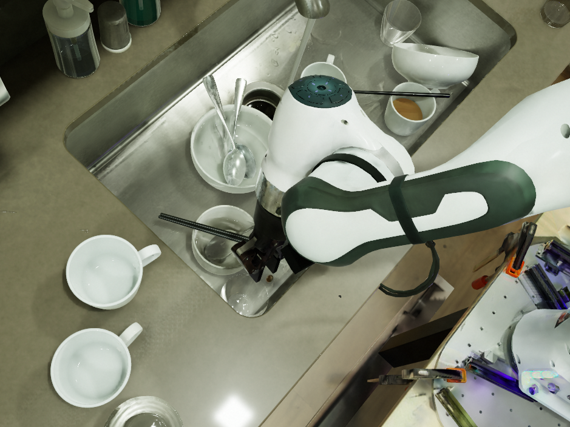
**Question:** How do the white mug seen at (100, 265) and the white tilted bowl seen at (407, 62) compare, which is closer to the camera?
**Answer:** white mug

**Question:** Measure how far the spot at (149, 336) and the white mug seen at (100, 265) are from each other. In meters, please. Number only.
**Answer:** 0.115

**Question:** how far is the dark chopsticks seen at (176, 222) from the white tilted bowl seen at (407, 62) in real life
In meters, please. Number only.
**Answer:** 0.526

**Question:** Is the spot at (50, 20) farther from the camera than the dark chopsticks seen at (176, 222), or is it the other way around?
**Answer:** dark chopsticks seen at (176, 222)

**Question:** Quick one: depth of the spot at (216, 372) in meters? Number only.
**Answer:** 0.763

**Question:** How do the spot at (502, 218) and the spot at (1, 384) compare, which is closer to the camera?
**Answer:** spot at (502, 218)

